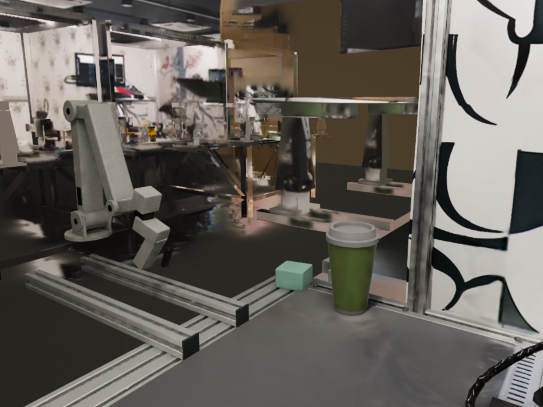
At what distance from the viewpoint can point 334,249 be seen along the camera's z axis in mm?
727

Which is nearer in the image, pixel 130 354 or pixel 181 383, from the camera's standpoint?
pixel 181 383

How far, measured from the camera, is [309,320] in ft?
2.42

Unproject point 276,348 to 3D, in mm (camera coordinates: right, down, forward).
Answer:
(9, 214, 654)

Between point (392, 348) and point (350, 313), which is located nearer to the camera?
point (392, 348)

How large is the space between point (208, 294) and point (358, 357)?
28.9cm

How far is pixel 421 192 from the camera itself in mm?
726

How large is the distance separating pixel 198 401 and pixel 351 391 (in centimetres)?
18.8

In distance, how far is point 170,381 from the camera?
1.924 feet

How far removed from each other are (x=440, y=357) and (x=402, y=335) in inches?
2.86

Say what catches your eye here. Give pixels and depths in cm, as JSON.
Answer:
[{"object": "mint green box", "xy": [293, 272], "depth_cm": 85.8}, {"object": "green cup", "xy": [350, 237], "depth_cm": 70.7}]

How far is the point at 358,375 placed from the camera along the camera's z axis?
584 mm

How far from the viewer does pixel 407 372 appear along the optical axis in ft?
1.92

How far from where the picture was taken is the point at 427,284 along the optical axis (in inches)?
29.90

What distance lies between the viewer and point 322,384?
1.866 ft

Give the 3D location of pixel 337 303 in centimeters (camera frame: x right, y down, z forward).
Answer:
(11.4, 17.2, 75.6)

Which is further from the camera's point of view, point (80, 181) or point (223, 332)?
point (80, 181)

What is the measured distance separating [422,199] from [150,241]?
1.487ft
